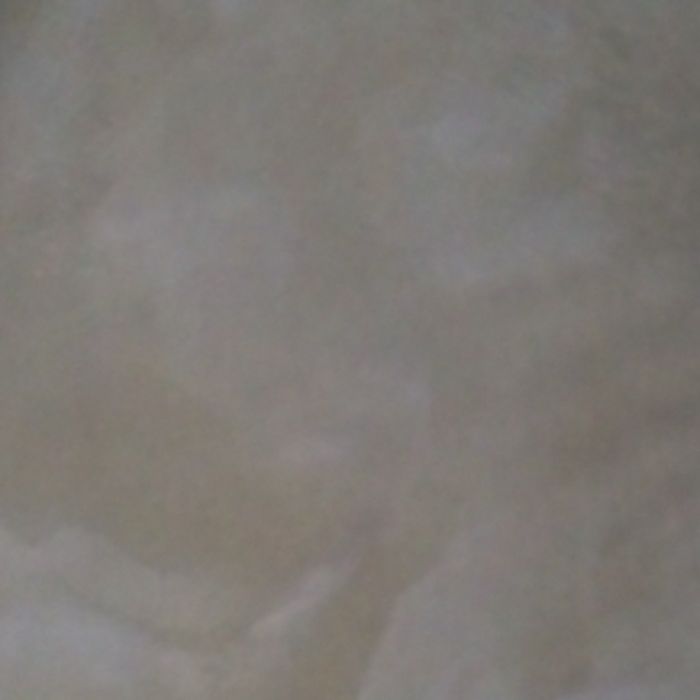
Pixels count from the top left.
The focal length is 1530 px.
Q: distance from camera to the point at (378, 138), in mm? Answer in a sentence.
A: The point at (378, 138) lies at roughly 198 mm from the camera.
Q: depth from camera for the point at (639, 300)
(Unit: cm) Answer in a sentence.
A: The range from the camera to the point at (639, 300) is 20.7 cm.
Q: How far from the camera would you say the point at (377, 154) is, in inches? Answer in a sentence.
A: The point at (377, 154) is at a depth of 7.8 in.
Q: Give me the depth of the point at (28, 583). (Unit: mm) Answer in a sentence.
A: The depth of the point at (28, 583) is 197 mm.
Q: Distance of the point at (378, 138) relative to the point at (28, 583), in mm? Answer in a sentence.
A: From the point at (28, 583) to the point at (378, 138) it is 73 mm.
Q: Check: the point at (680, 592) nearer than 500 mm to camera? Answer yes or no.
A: yes
